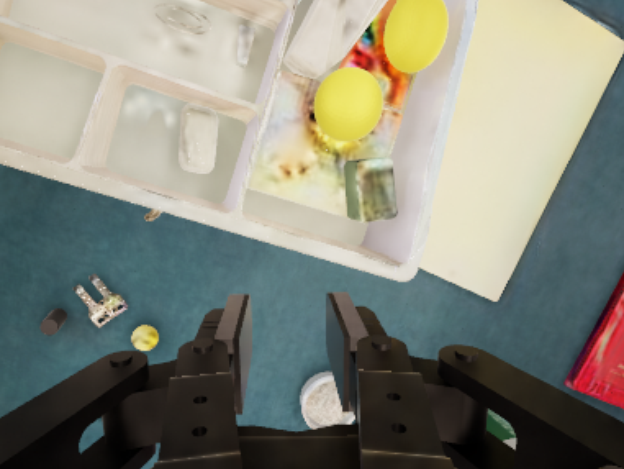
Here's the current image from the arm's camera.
the yellow ball at (x=362, y=105) distance from lens:
20.4 cm
the yellow toy at (x=425, y=12) distance from lens:
20.6 cm
point (x=348, y=258) distance from lens:
20.3 cm
point (x=339, y=440) distance from lens:
8.1 cm
the small silver keys at (x=108, y=297) distance from lens:
40.8 cm
the small rectangular block at (x=361, y=176) distance from lens:
21.9 cm
farther from lens, point (x=246, y=128) or point (x=549, y=125):
point (x=549, y=125)
point (x=33, y=209) distance from lens:
38.4 cm
